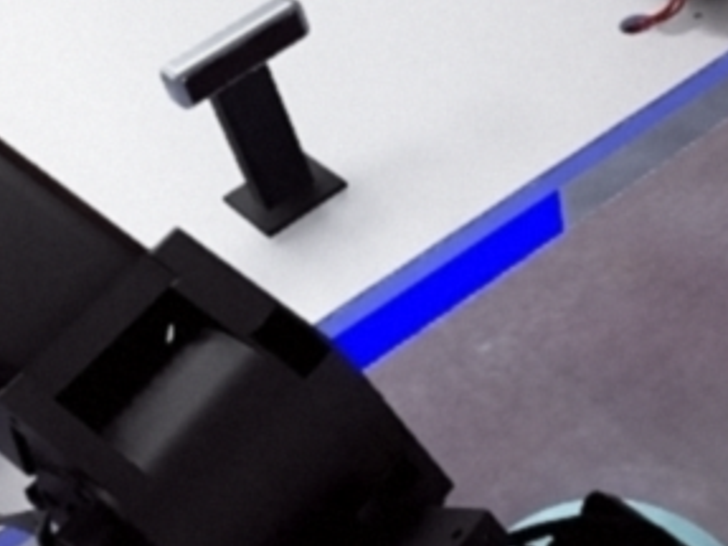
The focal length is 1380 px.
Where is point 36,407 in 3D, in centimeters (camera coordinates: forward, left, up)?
(29.1, 6.9, -2.8)

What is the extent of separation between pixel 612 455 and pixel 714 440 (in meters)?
0.045

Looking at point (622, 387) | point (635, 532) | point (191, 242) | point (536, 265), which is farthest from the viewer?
point (536, 265)

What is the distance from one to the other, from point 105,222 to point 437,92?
58.2 cm

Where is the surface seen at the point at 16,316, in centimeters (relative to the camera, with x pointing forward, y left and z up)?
(30.8, 7.8, -1.0)

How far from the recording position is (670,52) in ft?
2.767

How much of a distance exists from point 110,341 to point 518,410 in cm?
38.9

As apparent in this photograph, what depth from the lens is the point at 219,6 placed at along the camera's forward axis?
1070 mm

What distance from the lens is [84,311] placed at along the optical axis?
12.02 inches

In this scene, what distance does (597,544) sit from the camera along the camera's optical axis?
0.446 meters

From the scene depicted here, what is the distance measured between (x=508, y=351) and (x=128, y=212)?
308 millimetres

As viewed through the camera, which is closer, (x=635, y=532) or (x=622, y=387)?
(x=635, y=532)

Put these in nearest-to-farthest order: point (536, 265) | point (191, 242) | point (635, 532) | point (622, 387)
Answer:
1. point (191, 242)
2. point (635, 532)
3. point (622, 387)
4. point (536, 265)

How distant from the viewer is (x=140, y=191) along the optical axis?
2.967 feet

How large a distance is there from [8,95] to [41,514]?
0.799 m

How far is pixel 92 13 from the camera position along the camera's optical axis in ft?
3.701

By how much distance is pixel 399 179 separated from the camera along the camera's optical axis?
82.9 cm

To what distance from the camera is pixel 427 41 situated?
3.075ft

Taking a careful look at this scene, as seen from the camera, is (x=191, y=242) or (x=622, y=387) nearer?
(x=191, y=242)

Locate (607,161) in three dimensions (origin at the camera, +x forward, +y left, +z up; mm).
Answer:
(1987, -347, 160)

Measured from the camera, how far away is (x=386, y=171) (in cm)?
83.9

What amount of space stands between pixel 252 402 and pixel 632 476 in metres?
0.357
